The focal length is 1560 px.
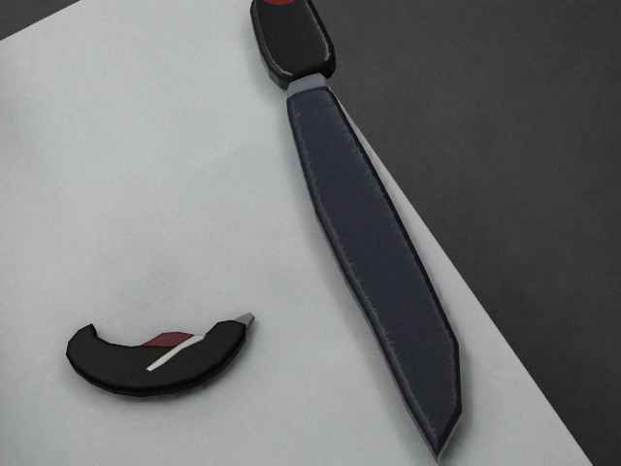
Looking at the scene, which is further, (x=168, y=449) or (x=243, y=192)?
(x=243, y=192)

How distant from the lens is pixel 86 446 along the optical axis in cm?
131.3

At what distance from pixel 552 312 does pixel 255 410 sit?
88.5 centimetres

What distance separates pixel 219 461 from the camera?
4.270 feet

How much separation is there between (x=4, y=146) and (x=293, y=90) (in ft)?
0.895

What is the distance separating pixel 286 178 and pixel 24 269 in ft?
0.814

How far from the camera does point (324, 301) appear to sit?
4.463ft

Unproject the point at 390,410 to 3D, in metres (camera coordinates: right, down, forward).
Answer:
(0.067, 0.149, 1.314)

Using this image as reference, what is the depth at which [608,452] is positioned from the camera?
2033 millimetres

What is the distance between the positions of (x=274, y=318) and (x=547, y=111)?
1.007 m

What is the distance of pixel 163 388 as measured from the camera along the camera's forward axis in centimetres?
131.3

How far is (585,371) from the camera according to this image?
6.832 ft

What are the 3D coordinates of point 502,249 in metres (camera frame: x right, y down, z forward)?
(0.265, 0.022, 2.166)

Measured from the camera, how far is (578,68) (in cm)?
228.6

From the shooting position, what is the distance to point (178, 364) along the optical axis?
1.319m

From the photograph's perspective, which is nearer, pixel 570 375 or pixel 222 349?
pixel 222 349

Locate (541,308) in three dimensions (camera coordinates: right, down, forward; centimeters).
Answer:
(31.3, 10.2, 212.5)

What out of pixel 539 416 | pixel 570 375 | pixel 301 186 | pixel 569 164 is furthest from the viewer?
pixel 569 164

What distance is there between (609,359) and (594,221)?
0.671ft

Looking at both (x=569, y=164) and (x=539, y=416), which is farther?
(x=569, y=164)

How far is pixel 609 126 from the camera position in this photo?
224.1cm

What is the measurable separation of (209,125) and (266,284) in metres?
0.171

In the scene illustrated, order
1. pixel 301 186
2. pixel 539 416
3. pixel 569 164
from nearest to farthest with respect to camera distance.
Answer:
pixel 539 416 < pixel 301 186 < pixel 569 164
